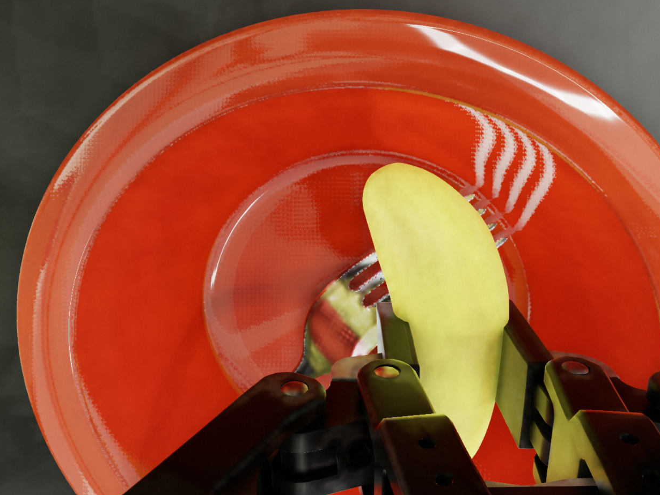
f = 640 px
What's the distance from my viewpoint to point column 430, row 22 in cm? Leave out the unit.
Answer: 13.1
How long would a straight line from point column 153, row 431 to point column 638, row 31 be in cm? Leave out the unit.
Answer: 17.8
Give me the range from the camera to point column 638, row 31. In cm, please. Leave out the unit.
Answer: 17.5
